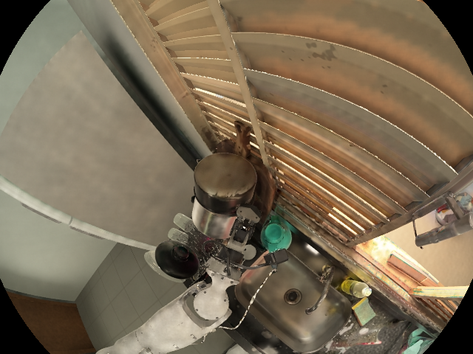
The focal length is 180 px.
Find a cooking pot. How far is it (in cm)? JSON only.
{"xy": [219, 180], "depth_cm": 43.2}
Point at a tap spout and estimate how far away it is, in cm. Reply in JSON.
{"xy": [307, 312], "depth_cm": 37.1}
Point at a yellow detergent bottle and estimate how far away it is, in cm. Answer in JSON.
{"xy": [355, 289], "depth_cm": 38.2}
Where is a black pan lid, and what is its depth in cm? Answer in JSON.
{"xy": [179, 261], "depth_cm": 55.8}
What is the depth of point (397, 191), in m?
0.183
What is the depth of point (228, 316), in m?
0.299
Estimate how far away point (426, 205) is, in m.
0.126
